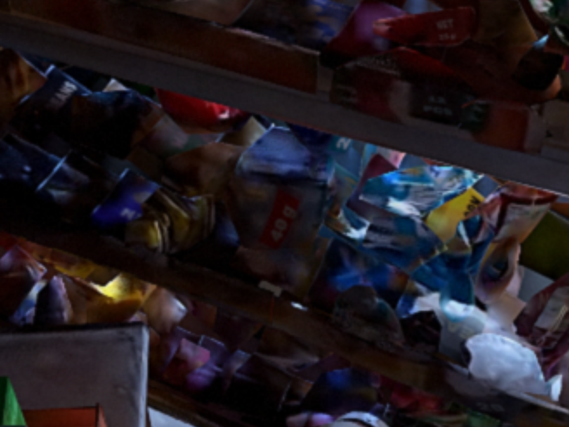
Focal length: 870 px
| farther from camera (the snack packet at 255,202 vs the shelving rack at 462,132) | the snack packet |
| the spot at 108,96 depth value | 44 inches |
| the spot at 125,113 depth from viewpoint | 44 inches |
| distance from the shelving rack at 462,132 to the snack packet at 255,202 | 14 inches |
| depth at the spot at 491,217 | 39 inches |
